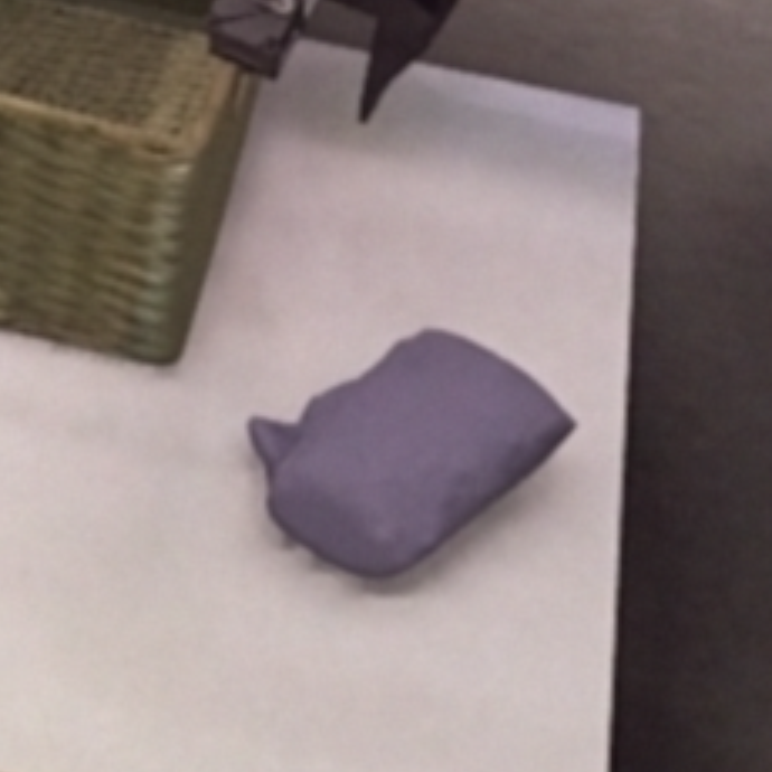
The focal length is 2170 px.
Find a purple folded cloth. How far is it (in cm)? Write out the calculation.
Location: (478, 424)
Endpoints: (272, 523), (539, 383)
Size in the image = sqrt((539 - 272)**2 + (523 - 383)**2) = 301 px
Actual size ~ 11.8 cm
Depth = focal length * actual size / size in the image = 2170 * 11.8 / 301 = 85.1 cm
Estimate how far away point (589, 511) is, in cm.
87.6
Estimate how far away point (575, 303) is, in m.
0.988
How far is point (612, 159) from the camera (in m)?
1.089
